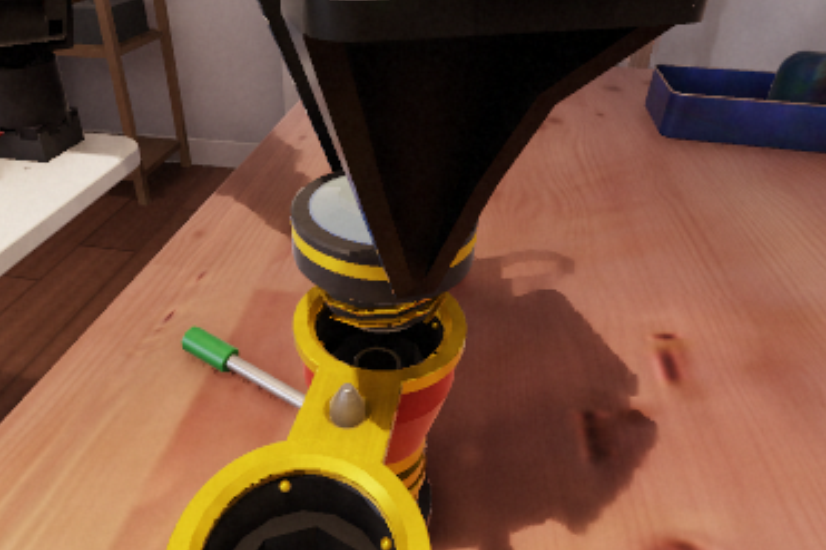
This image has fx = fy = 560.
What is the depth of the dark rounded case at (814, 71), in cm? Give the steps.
Real size ≈ 4.7 cm
Endpoints: (812, 104), (816, 51)
Apparent size = √((816 − 812)² + (104 − 51)²) = 53 px
Distance from the camera = focal length × real size ÷ apparent size = 560 × 4.7 ÷ 53 = 49.7 cm
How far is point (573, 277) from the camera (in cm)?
35.9
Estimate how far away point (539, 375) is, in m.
0.286
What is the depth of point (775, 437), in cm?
25.4
